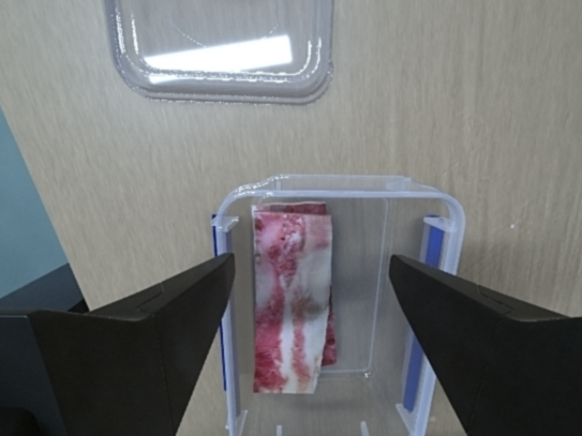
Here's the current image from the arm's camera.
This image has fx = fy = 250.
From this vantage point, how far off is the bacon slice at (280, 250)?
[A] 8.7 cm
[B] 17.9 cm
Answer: B
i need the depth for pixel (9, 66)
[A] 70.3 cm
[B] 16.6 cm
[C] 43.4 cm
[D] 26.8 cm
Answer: B
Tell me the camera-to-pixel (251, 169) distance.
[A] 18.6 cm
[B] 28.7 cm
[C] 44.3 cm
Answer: A
